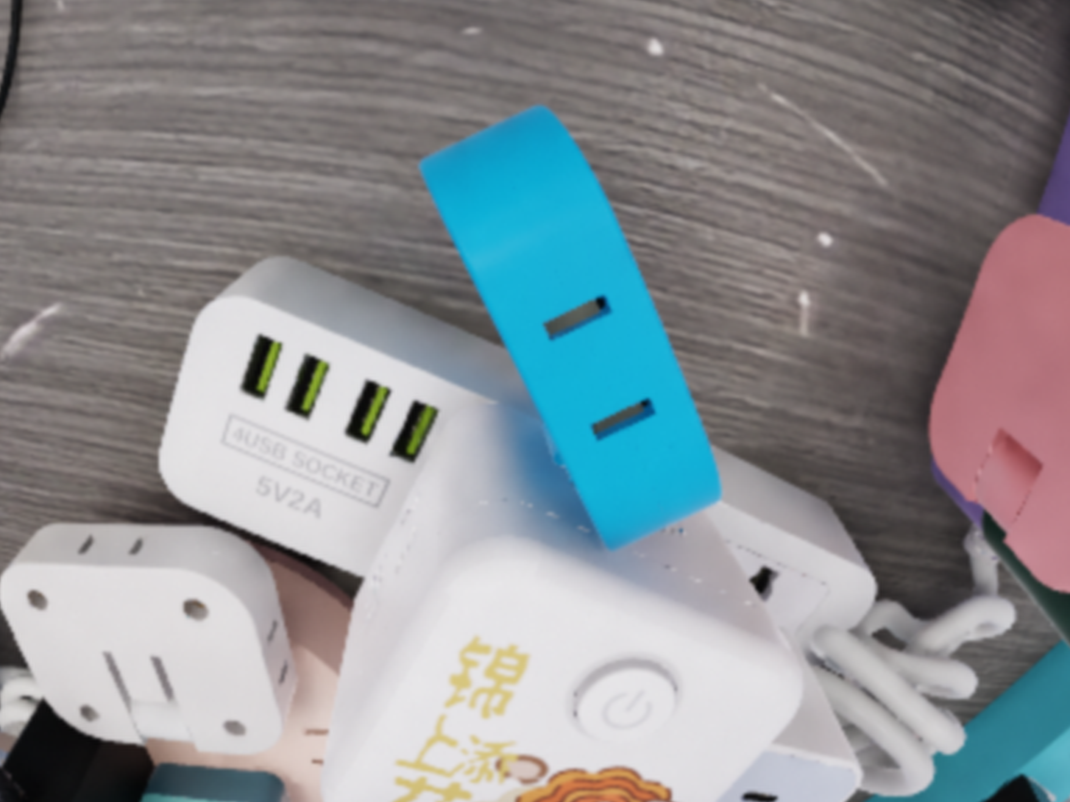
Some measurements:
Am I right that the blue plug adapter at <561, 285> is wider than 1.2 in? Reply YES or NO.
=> NO.
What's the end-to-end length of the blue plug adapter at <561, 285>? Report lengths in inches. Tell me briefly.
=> About 2.0 in.
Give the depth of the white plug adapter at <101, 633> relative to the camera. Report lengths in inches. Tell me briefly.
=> Roughly 5.9 in.
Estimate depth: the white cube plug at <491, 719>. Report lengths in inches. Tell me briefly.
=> About 3.7 in.
